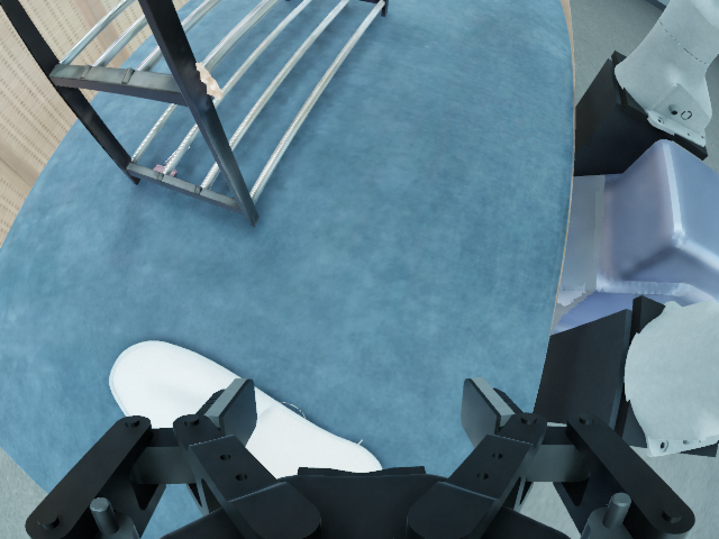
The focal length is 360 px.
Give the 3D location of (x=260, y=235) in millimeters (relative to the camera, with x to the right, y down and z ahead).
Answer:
(-102, -35, 363)

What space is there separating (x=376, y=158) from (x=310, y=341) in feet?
0.695

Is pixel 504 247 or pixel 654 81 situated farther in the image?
pixel 654 81

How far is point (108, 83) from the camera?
19.0 cm

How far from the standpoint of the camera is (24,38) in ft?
0.513

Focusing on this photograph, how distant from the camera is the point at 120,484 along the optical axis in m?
0.065

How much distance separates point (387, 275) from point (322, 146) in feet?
0.554

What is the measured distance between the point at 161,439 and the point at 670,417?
1.347 ft

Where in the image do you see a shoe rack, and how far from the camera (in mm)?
(185, 84), 174 mm

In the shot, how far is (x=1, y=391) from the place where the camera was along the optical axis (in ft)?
0.960

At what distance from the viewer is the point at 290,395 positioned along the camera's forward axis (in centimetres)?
31.4

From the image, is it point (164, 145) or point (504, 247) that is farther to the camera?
point (164, 145)

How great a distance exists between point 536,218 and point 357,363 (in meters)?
0.253

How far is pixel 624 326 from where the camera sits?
341mm

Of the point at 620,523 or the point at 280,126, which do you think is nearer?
the point at 620,523

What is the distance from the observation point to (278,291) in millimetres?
345

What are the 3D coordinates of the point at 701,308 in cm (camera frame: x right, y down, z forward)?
(35.5, 4.0, 25.8)

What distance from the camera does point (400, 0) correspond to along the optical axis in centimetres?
51.0
